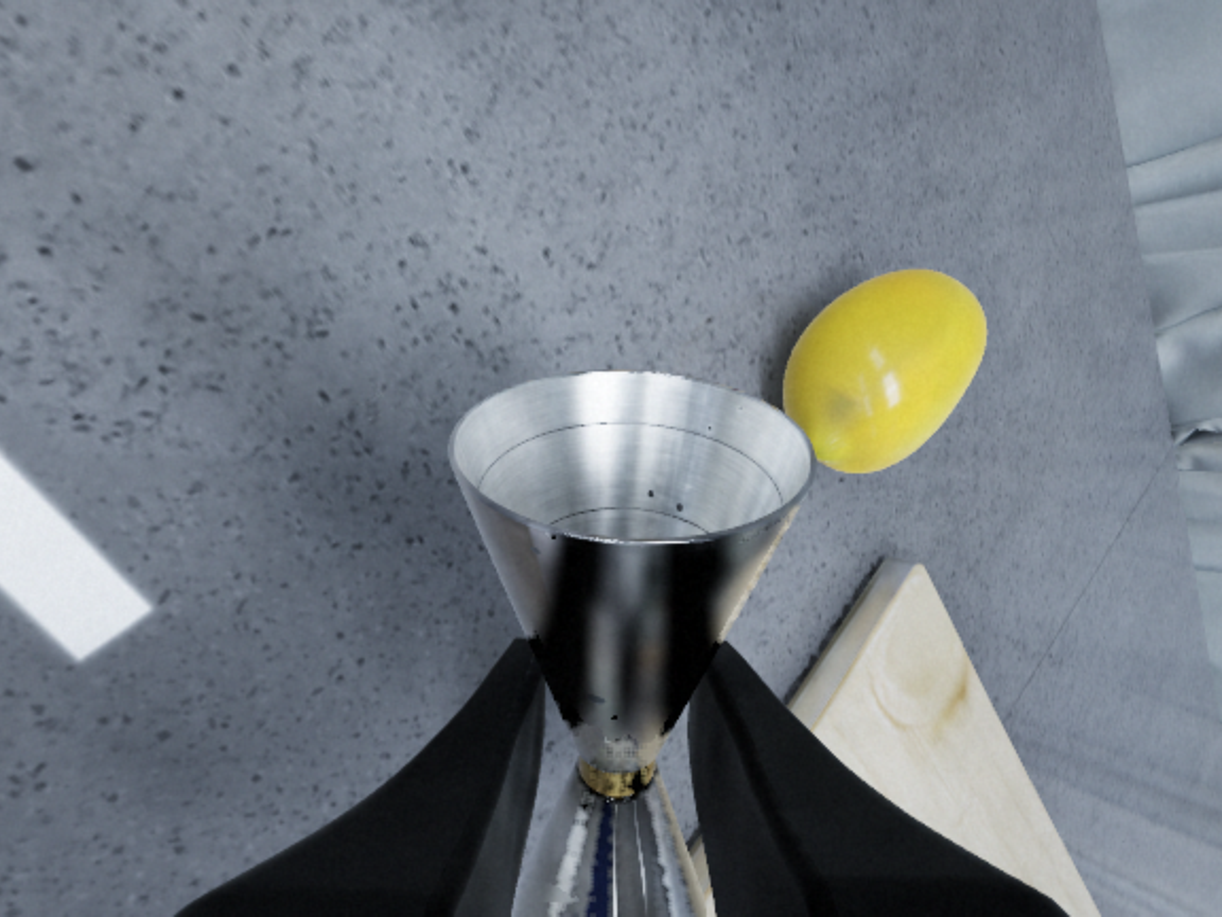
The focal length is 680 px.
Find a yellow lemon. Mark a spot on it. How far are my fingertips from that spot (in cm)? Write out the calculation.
Where the fingertips would meet: at (617, 680), depth ≈ 12.2 cm
Yellow lemon: at (883, 372), depth ≈ 21.0 cm
Forward = object depth - fingertip depth = 21.0 - 12.2 = 8.8 cm
Right of the fingertips ≈ 8.1 cm
Down from the fingertips ≈ -6.7 cm
Distance = sqrt(forward^2 + right^2 + down^2) = sqrt(8.8^2 + 8.1^2 + (-6.7)^2) = 13.7 cm
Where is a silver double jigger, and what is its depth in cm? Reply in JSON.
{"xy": [597, 580], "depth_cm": 7.3}
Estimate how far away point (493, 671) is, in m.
0.102
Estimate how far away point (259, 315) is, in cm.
16.1
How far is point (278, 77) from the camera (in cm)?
15.9
